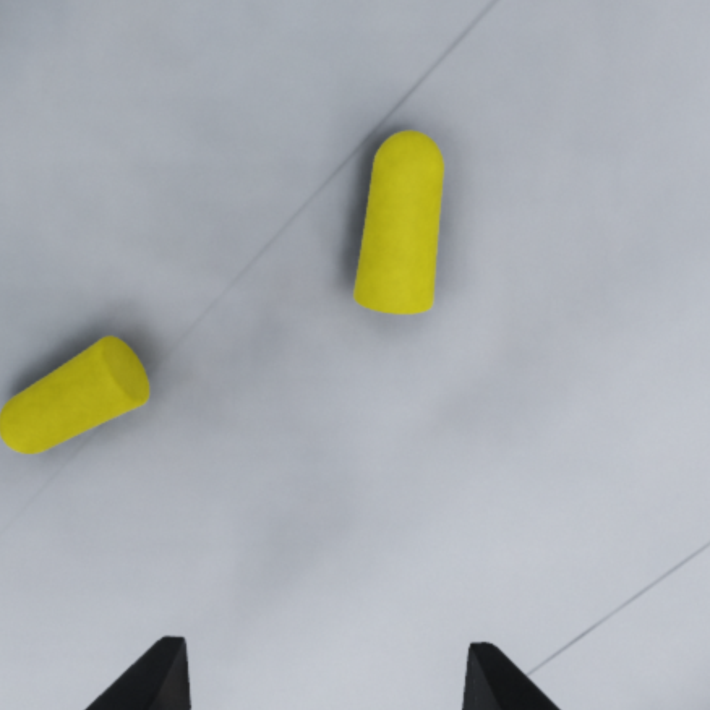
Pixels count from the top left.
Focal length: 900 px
**Question:** Looking at this photo, is pixel column 268, row 566 or pixel column 174, row 273 farther from where the picture was taken?
**Answer:** pixel column 268, row 566

**Question:** How far would I have to move to get from pixel column 547, row 253 to pixel column 337, row 307 in a straight line, in cm?
**Answer:** approx. 3.2 cm

**Question:** Does pixel column 279, row 365 fall at a range of less than 6 cm from the camera?
**Answer:** no

**Question:** From this vantage point, how far off is pixel column 660, row 318, in cm?
**Answer:** approx. 14.1 cm

**Question:** What's the camera depth reading for pixel column 547, row 253, in cm?
**Answer:** approx. 13.6 cm

**Question:** Next, the distance between pixel column 279, row 365 and pixel column 550, row 295. Report lengths in cm.
**Answer:** approx. 4.3 cm

